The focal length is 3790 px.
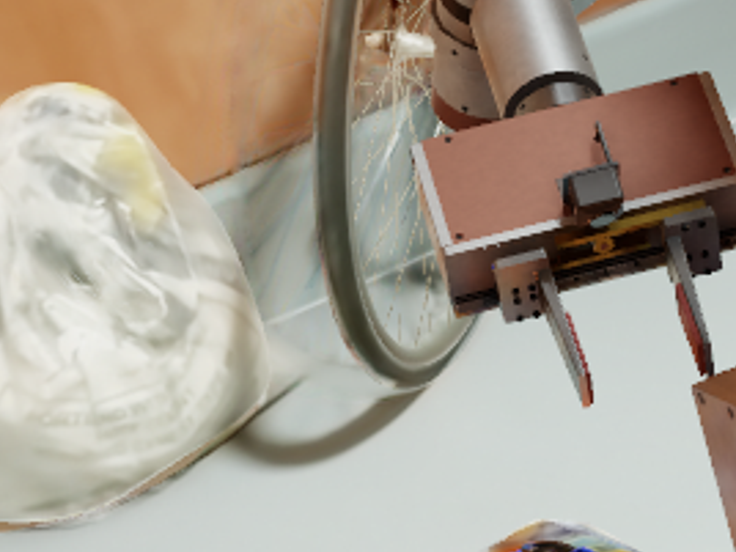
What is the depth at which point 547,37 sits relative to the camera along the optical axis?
190.0 centimetres

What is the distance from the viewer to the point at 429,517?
327.4 centimetres

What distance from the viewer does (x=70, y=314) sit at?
131.89 inches

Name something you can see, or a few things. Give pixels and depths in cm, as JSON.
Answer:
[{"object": "tied plastic bag", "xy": [23, 276], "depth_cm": 334.0}]

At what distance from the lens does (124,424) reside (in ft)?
11.036

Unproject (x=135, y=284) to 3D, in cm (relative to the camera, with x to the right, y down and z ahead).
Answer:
(-20.6, 0.7, 336.9)

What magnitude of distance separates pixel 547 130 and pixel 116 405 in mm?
1542

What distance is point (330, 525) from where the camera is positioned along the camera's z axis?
10.815ft

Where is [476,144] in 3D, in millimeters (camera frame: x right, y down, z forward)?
(53, -64, 1858)

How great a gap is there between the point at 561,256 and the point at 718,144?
94 millimetres

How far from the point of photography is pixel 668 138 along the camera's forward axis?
6.037ft

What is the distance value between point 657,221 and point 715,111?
7.3cm

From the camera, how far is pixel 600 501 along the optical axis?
3.240 m

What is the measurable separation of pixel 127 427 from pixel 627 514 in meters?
0.465

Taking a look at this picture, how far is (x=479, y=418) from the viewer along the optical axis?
11.193 ft
